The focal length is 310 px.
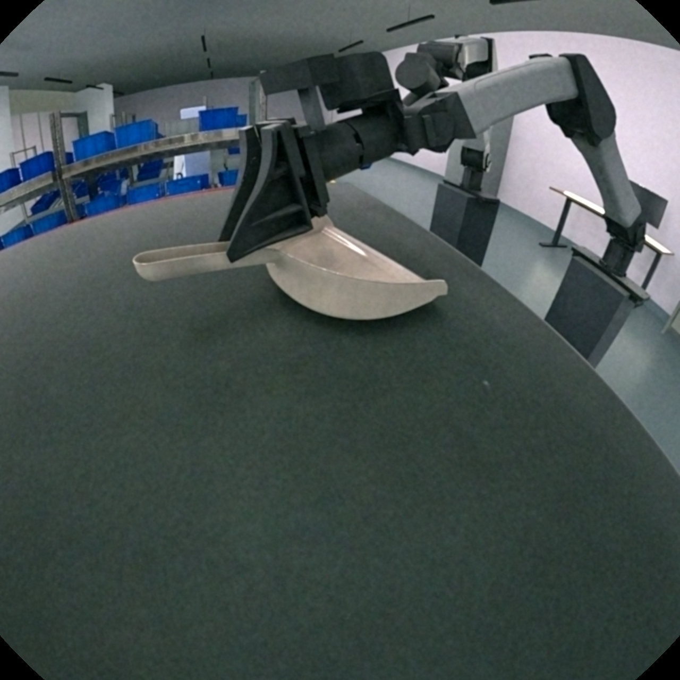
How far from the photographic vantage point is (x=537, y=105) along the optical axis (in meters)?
0.238

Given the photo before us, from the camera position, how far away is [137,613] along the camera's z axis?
0.354 ft

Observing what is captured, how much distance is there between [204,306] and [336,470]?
0.817 feet

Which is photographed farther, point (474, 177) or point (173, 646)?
point (474, 177)

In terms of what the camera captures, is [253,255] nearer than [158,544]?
No

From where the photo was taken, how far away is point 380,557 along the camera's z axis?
0.525 ft

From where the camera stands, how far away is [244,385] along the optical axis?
10.24 inches

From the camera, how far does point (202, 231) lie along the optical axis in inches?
20.89

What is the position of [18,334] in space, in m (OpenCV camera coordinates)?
(-0.470, -0.007, 0.279)

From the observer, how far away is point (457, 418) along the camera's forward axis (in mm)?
246

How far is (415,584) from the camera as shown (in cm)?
14.5

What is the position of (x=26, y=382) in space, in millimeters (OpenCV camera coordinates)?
(-359, 49, 224)

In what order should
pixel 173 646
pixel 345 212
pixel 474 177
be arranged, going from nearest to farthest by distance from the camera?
pixel 173 646 → pixel 345 212 → pixel 474 177

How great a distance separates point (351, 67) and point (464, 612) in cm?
42.7

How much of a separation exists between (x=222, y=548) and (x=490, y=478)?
196 mm

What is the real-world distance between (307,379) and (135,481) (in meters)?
0.170

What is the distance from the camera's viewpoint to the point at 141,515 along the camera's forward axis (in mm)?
160
